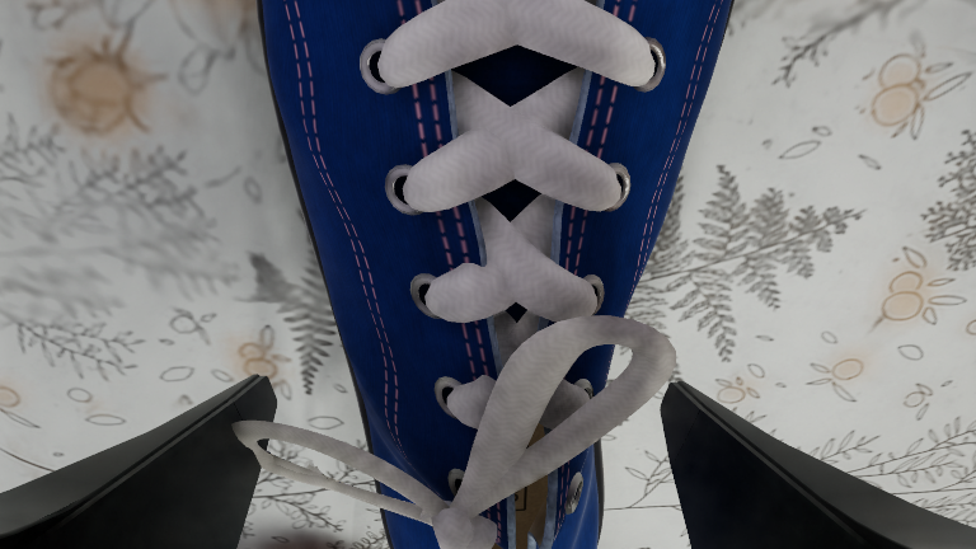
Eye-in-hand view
**How much reach is still needed along the approach axis to get level with point (71, 345)?**
3.1 centimeters

**Is point (601, 18) located at the right of the gripper, in this picture? (yes/no)**
Yes

**Lateral offset, tool tip to point (71, 345)?**
Left: 11.2 centimeters

**How much farther forward along the gripper's axis is point (601, 18) than the fingertips?**
1.1 centimeters

**Give me the side offset to point (784, 299), measured from the fingertips.**
Right: 8.5 centimeters

**Would a 2 centimeters advance of the TCP along its approach vector fall short of point (784, 299)? (yes/no)**
Yes

